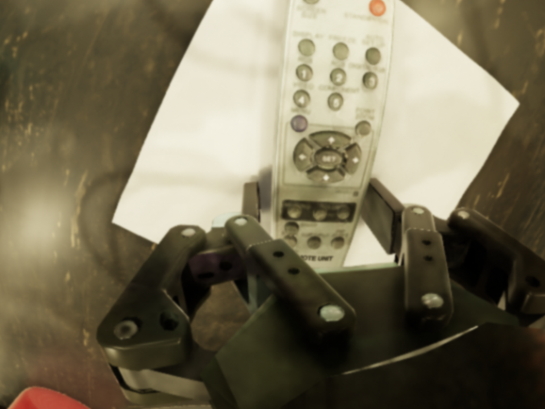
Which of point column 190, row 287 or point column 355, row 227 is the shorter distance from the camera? It looks like point column 190, row 287 is nearer.
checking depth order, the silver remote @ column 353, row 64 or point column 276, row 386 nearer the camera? point column 276, row 386
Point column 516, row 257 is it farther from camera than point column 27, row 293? no
